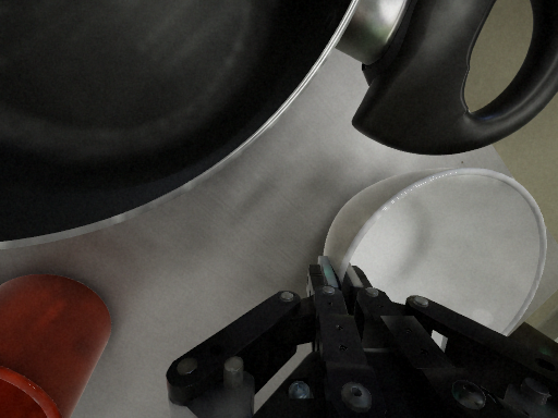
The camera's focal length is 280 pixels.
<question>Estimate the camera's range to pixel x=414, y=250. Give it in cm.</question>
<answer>22.7</answer>
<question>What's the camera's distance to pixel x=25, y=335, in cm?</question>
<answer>13.5</answer>
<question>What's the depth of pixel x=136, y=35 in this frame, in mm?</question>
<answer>155</answer>
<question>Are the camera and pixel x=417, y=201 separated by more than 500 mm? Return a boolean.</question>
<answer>false</answer>
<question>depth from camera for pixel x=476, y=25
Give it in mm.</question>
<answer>81</answer>
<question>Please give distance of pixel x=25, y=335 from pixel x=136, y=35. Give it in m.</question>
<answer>0.166</answer>
